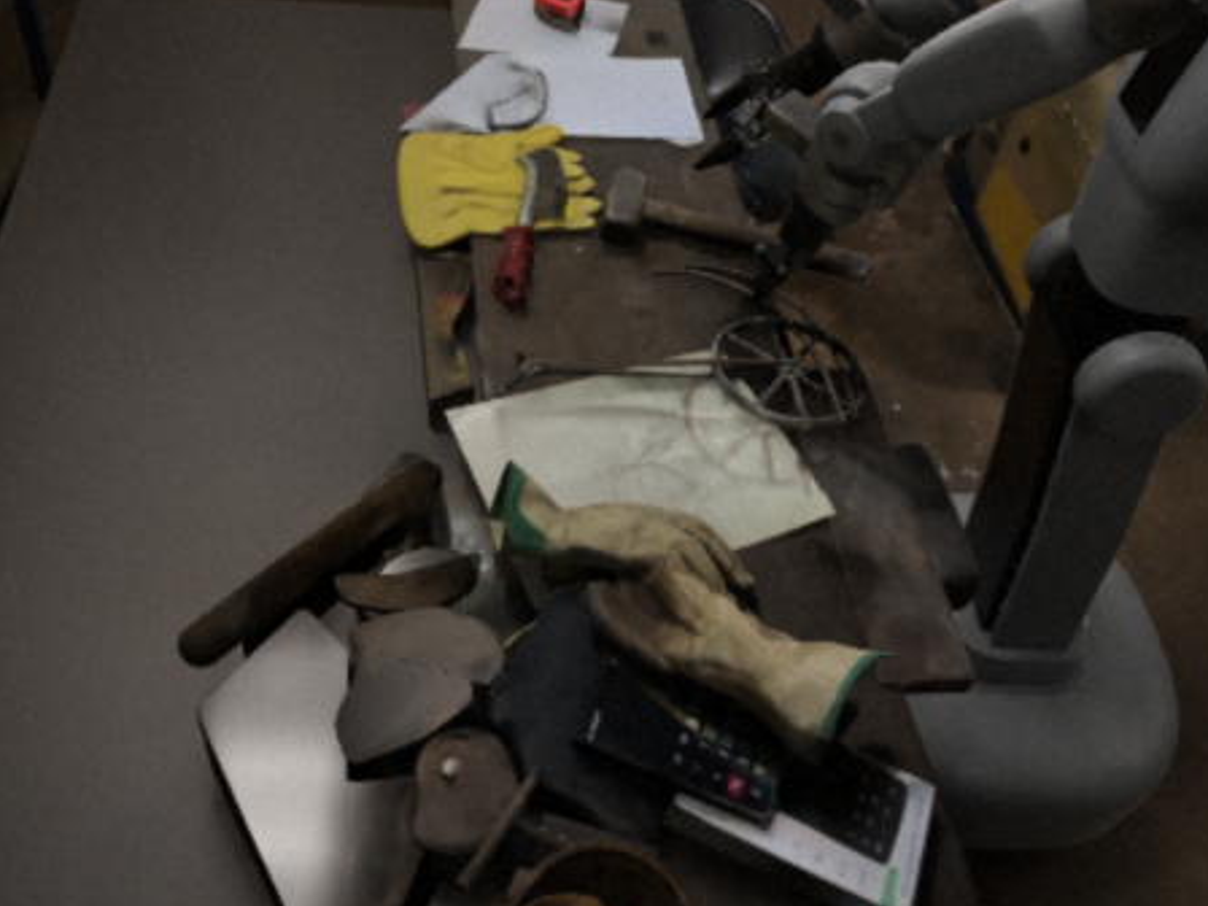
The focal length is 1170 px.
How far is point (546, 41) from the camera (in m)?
1.594
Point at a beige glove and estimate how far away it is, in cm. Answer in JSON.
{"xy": [723, 645], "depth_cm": 82.9}
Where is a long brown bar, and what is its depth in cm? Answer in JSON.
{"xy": [195, 645], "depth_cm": 82.4}
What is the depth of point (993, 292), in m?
2.865
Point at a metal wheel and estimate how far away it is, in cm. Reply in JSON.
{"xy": [786, 365], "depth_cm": 118.5}
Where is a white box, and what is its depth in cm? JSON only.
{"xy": [869, 864], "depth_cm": 82.0}
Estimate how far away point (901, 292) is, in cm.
280.6
